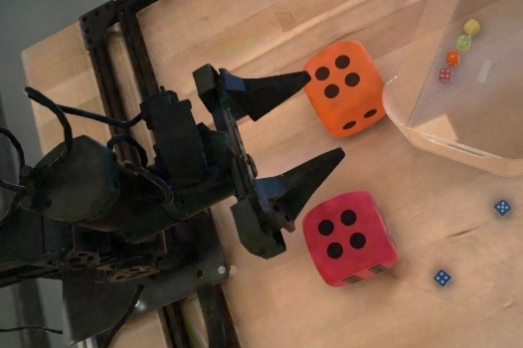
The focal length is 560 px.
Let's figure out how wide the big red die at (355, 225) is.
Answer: 89 millimetres
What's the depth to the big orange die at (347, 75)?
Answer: 614 millimetres
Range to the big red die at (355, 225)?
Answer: 569 millimetres
